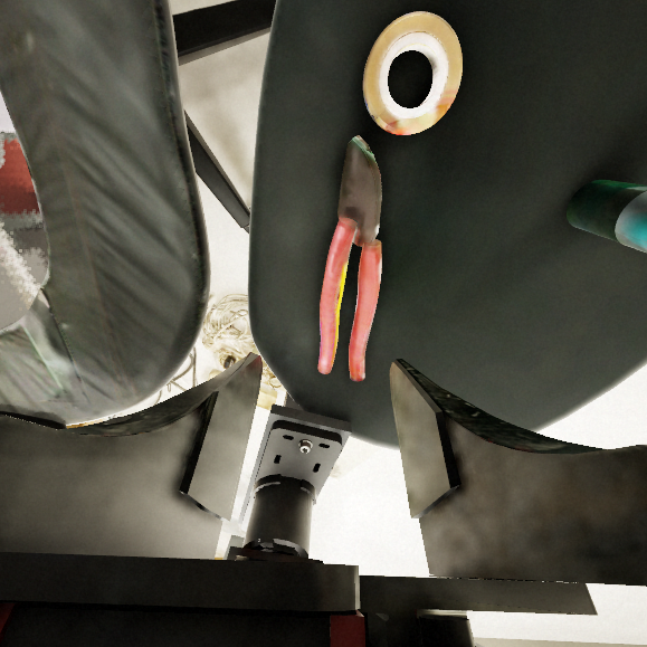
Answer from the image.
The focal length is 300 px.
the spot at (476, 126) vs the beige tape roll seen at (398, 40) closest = The beige tape roll seen at (398, 40)
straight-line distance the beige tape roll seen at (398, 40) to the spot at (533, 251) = 0.159 metres
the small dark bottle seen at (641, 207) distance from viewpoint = 0.152 metres
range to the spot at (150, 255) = 0.185 metres
